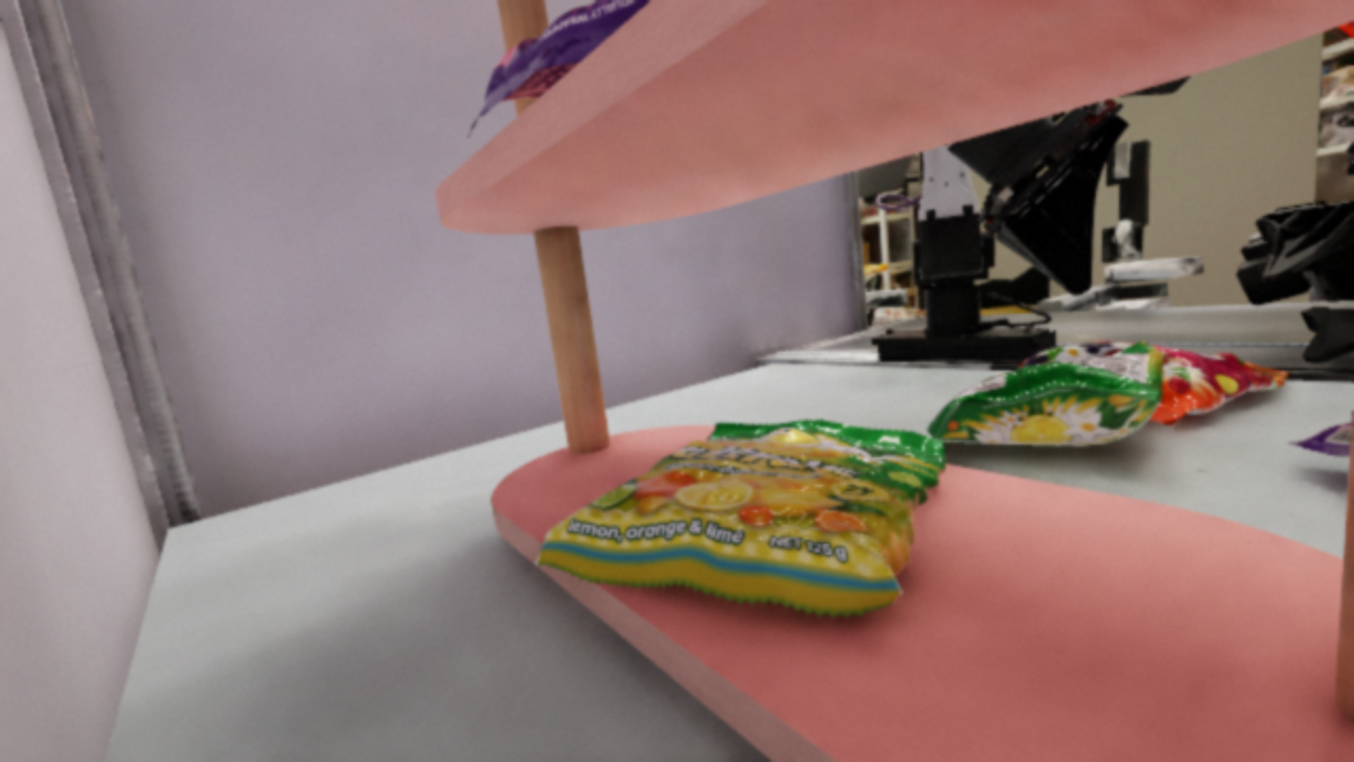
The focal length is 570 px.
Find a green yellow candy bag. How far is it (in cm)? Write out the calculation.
Location: (1033, 418)
Opposite edges: (1038, 364), (1055, 444)
Apparent size = sqrt((1055 - 1038)^2 + (444 - 364)^2) = 82 px
Physical size: about 5.1 cm
Depth = focal length * physical size / apparent size = 570 * 5.1 / 82 = 35.5 cm
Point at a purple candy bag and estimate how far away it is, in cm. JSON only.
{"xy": [1329, 439], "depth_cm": 28.6}
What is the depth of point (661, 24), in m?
0.122
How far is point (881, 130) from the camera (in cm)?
21.1
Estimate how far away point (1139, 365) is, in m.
0.377
